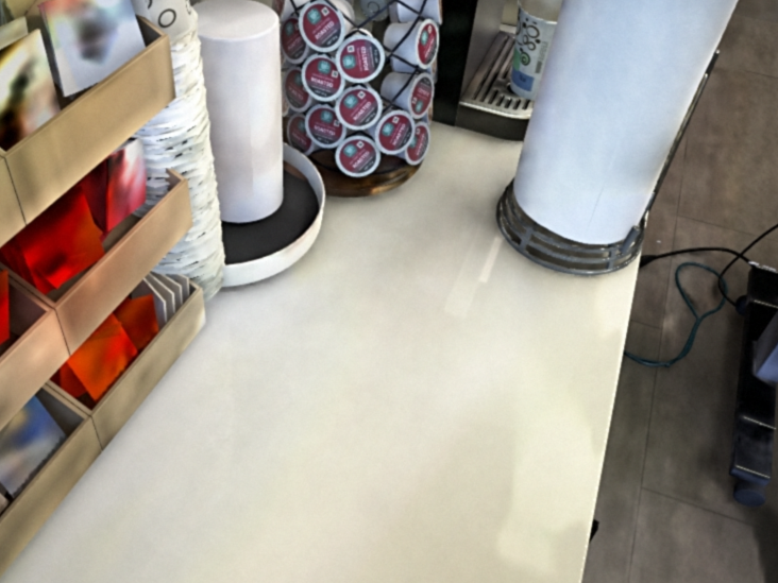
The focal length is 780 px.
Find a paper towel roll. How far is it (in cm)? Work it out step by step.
Location: (614, 70)
Edges: (551, 43), (690, 103)
Size in pixels = sqrt((690 - 551)^2 + (103 - 43)^2) = 151 px
Actual size: about 13.8 cm
Distance from the camera = focal length * actual size / size in pixels = 780 * 13.8 / 151 = 71.3 cm
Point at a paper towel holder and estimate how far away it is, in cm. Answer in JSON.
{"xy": [530, 230], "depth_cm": 84.2}
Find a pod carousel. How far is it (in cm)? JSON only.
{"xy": [345, 58], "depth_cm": 79.5}
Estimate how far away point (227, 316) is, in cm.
77.8
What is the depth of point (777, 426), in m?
1.753
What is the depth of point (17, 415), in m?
0.609
